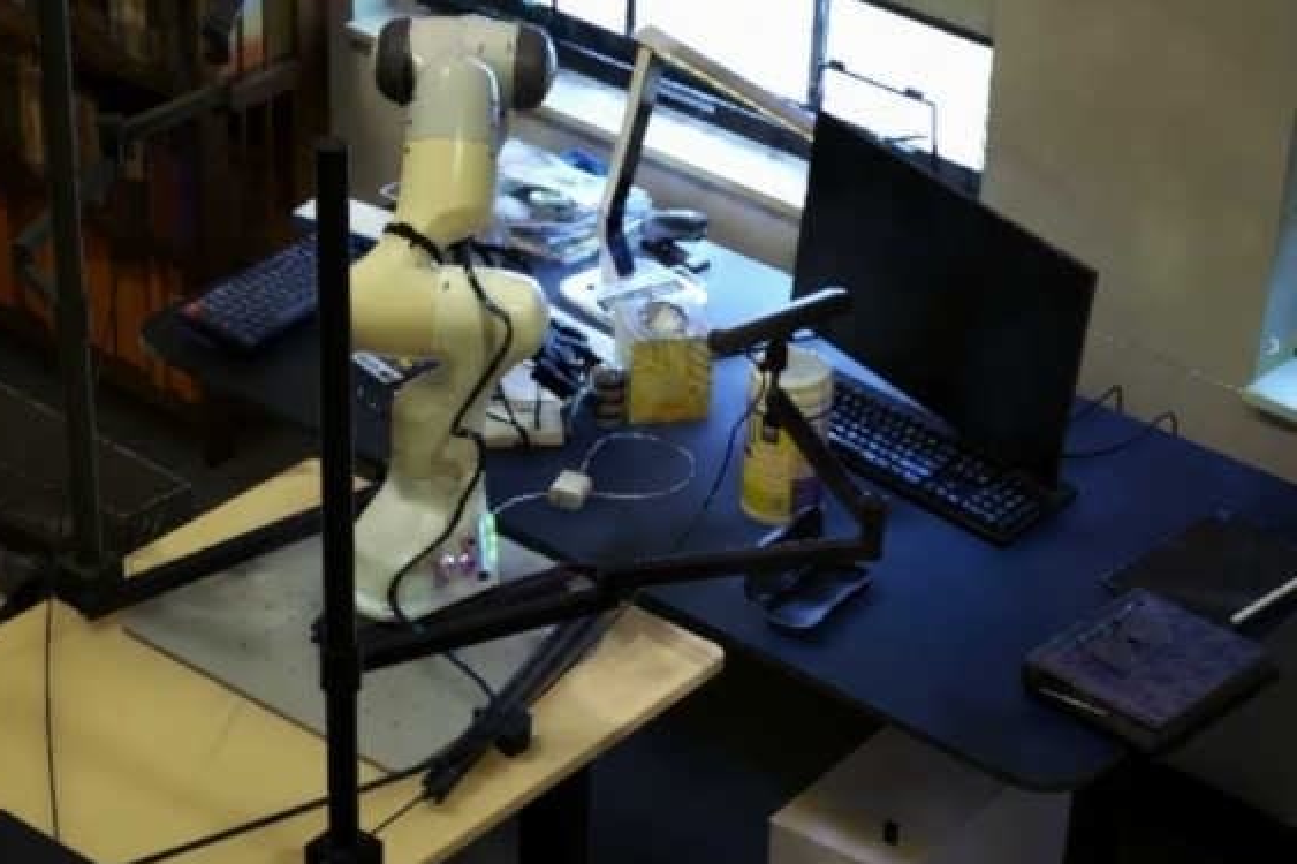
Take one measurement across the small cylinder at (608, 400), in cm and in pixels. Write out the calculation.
True span ≈ 8.4 cm
Edge pixels: (608, 364), (608, 425)
Span in pixels = 425 - 364 = 61 px
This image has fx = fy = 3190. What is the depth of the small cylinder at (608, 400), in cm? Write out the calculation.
Distance from the camera = focal length * true span / span in pixels = 3190 * 8.4 / 61 = 439.3 cm
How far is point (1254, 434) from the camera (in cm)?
437.4
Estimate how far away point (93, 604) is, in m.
3.801
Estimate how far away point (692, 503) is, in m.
4.147
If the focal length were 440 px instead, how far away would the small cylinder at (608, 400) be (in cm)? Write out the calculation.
Distance from the camera = focal length * true span / span in pixels = 440 * 8.4 / 61 = 60.6 cm
